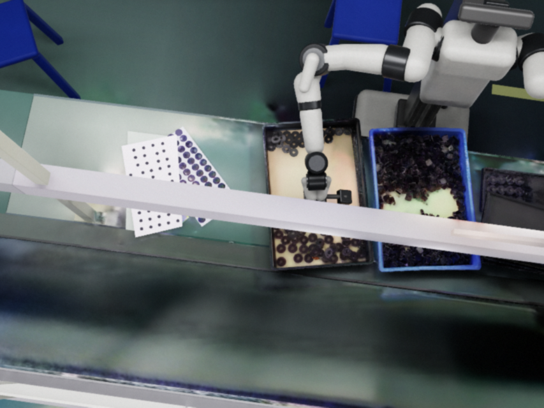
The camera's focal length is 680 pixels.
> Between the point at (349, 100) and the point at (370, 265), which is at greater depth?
The point at (349, 100)
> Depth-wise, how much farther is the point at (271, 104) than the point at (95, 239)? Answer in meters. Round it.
0.9 meters
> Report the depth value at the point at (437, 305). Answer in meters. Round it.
2.1 meters
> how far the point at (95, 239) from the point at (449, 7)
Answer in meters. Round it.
2.0 meters
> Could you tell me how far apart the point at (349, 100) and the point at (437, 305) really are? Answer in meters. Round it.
1.2 meters
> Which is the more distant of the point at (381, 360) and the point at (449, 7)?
The point at (449, 7)
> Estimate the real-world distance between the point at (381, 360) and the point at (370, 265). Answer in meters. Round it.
0.3 meters
